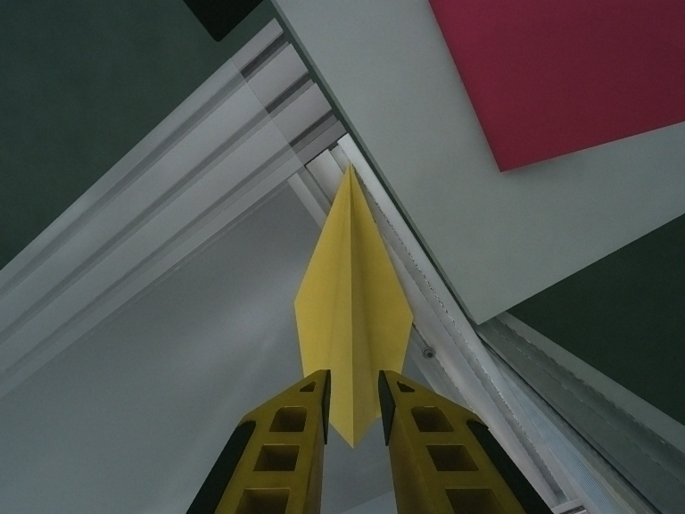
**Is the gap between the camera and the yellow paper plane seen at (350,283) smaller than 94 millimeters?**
no

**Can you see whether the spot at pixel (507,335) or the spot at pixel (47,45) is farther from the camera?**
spot at pixel (47,45)

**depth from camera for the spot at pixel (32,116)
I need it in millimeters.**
899

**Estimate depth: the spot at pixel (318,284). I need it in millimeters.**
181

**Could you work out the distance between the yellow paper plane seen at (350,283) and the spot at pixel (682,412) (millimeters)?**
1987

